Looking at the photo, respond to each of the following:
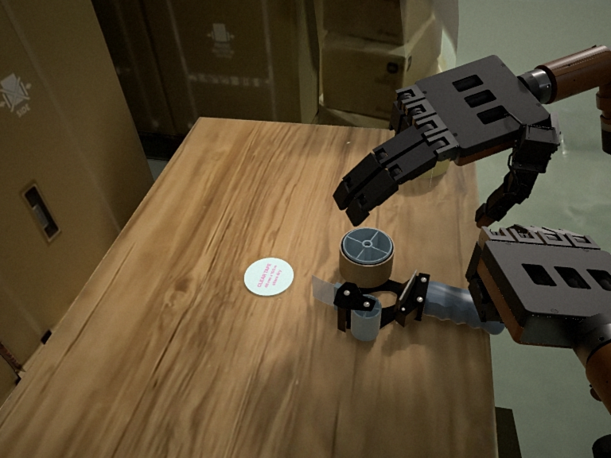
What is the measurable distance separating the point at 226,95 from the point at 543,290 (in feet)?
5.80

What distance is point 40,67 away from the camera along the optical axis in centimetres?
122.4

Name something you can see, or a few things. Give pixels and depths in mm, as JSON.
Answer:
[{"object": "tape core", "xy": [378, 275], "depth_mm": 697}]

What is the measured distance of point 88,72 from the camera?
139.8 cm

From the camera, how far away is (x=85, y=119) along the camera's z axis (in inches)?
55.54

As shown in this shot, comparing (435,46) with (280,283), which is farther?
(435,46)

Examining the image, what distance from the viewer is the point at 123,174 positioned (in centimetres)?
162.7

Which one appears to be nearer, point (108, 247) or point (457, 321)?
point (457, 321)

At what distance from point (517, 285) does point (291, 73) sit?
5.205 feet

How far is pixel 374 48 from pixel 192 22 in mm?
744

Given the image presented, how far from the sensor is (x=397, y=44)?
4.786 feet

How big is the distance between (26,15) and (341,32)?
85.8cm

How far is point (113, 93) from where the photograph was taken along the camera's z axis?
4.981ft

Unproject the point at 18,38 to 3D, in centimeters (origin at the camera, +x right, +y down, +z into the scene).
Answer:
(-68.1, -45.2, 114.9)

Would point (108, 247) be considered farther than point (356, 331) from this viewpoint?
Yes

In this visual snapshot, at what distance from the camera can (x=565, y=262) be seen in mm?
456

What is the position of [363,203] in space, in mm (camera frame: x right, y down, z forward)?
(71, -31, 600)

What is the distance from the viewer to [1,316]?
121.1cm
